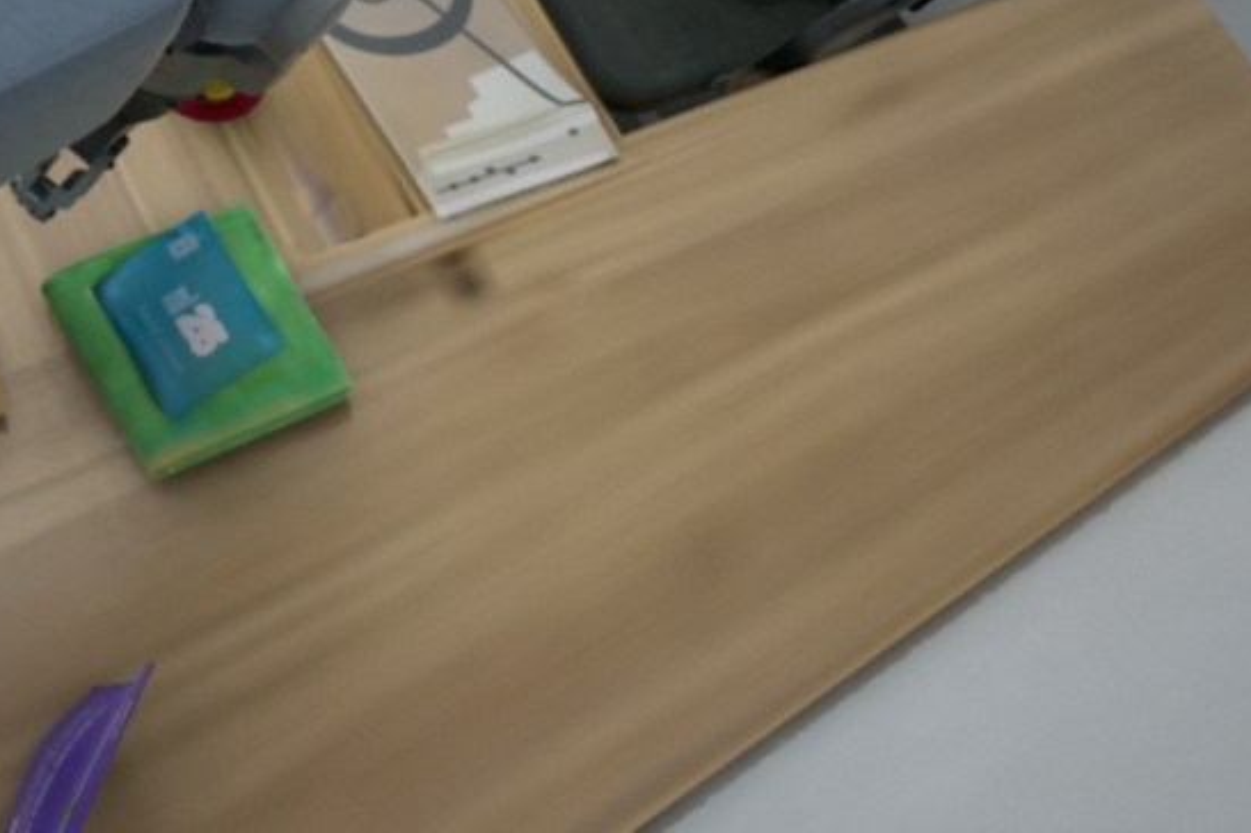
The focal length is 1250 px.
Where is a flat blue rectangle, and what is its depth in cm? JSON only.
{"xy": [216, 323], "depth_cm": 84.3}
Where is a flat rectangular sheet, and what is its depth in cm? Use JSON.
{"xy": [460, 49], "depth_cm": 104.0}
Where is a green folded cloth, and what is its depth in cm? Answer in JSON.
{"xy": [202, 431], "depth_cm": 81.6}
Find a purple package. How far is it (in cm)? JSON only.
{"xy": [56, 806], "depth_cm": 63.3}
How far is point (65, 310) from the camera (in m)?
0.82
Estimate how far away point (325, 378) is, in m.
0.85
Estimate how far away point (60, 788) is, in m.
0.64
